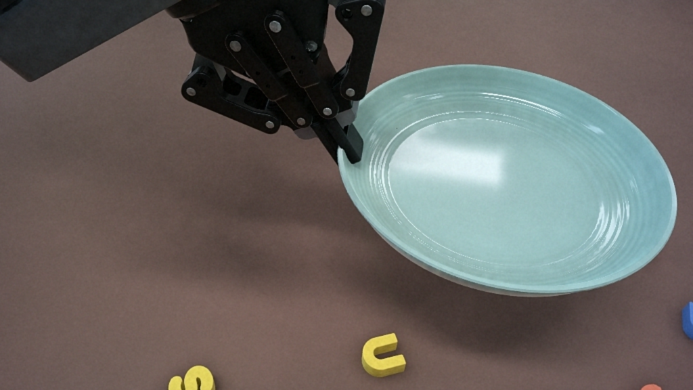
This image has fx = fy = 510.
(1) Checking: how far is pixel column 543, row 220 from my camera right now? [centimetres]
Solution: Approximately 30.6 cm.
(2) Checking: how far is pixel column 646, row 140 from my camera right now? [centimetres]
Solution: Approximately 32.2 cm.
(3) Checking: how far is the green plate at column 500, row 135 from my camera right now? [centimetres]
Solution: Approximately 36.1 cm.
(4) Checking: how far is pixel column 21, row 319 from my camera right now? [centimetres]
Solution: Approximately 34.1 cm.
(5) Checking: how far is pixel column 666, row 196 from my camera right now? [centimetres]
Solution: Approximately 29.1 cm.
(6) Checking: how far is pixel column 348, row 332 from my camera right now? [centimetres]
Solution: Approximately 34.2 cm.
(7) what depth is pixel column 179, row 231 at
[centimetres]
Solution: Approximately 39.9 cm.
